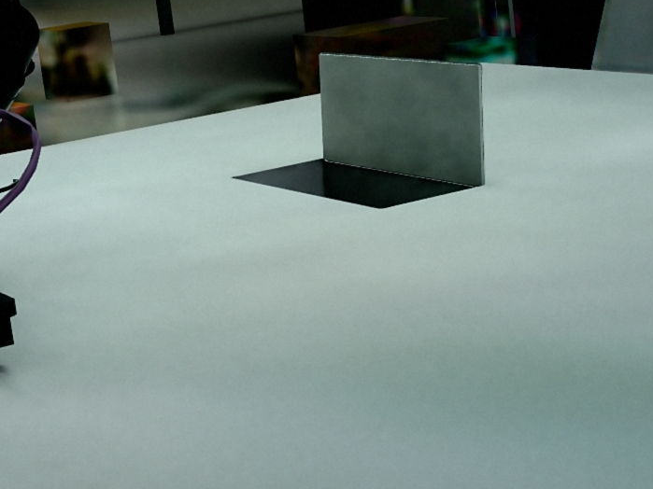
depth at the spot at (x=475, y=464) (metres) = 0.91
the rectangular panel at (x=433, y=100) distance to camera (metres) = 1.68
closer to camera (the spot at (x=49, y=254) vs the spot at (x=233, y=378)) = spot at (x=233, y=378)
